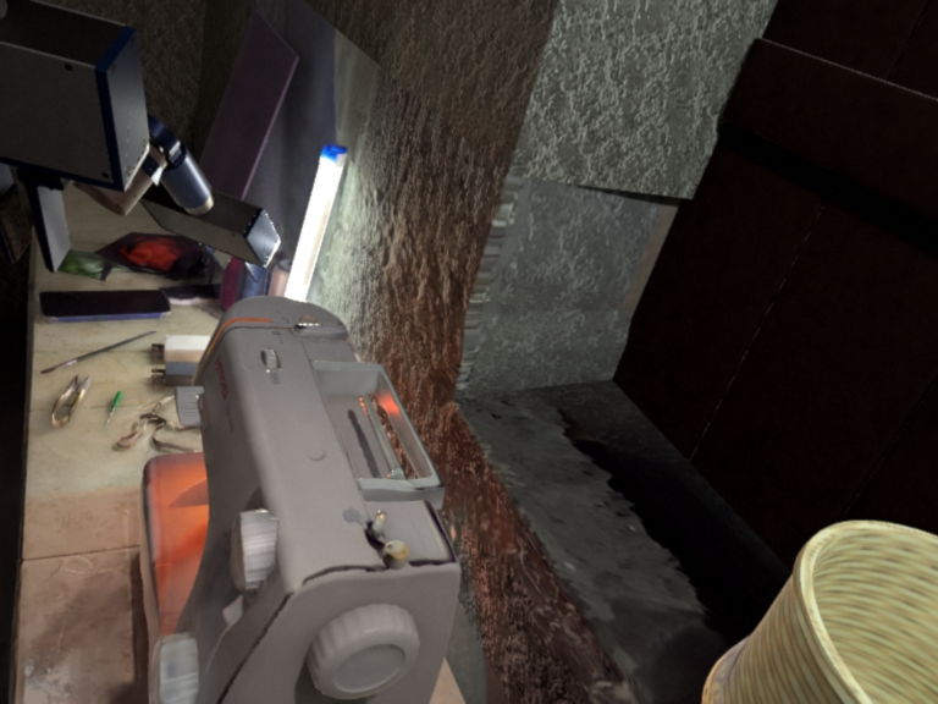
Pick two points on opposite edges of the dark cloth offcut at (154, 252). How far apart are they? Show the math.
Actual span ≈ 15.4 cm
Opposite edges: (111, 242), (197, 263)
Span in pixels = √((197 − 111)² + (263 − 242)²) = 89 px
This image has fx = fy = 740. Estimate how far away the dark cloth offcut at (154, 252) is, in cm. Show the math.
Distance from the camera = focal length × actual span / span in pixels = 740 × 15.4 / 89 = 128.0 cm
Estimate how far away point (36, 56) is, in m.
0.373
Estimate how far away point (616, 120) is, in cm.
63.7
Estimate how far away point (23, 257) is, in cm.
214.2
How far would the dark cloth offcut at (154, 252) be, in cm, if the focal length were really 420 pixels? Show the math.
Distance from the camera = focal length × actual span / span in pixels = 420 × 15.4 / 89 = 72.7 cm
